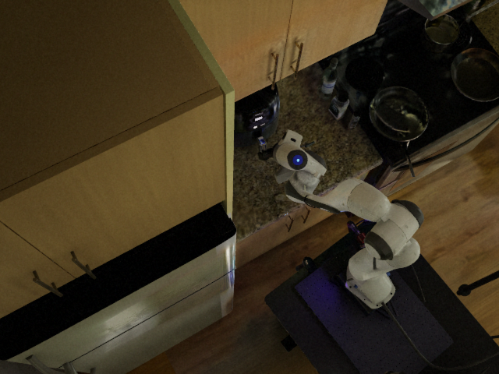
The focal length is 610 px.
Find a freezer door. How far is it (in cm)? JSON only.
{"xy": [129, 286], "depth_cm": 163.1}
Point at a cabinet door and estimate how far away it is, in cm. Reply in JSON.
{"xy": [144, 191], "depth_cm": 128.8}
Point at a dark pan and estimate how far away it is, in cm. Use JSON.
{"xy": [398, 122], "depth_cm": 269.5}
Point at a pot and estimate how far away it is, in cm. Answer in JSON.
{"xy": [443, 32], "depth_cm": 286.6}
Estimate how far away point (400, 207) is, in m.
1.929
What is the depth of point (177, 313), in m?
2.325
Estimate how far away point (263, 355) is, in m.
3.271
